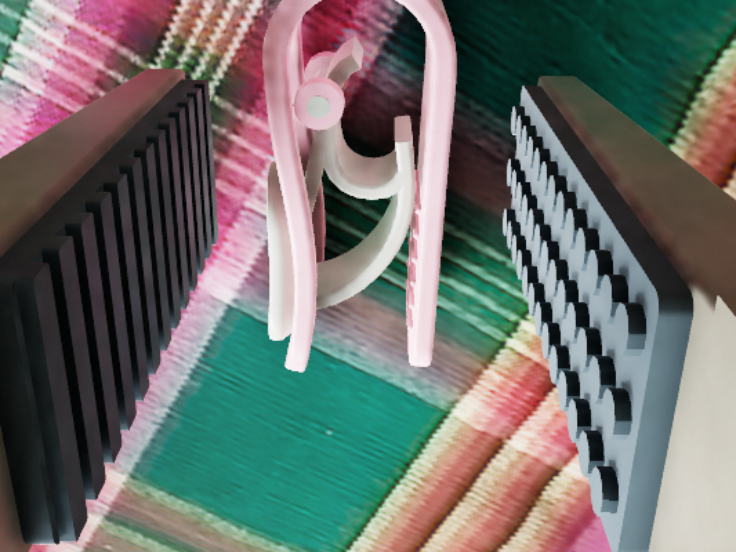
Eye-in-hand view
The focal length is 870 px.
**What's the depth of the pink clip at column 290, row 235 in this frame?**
Approx. 10.1 centimeters.

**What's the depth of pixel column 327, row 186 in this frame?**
Approx. 11.9 centimeters.

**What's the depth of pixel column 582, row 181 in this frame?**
Approx. 6.7 centimeters.

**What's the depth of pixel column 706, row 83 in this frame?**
Approx. 11.1 centimeters.

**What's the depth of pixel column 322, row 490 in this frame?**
Approx. 14.3 centimeters.

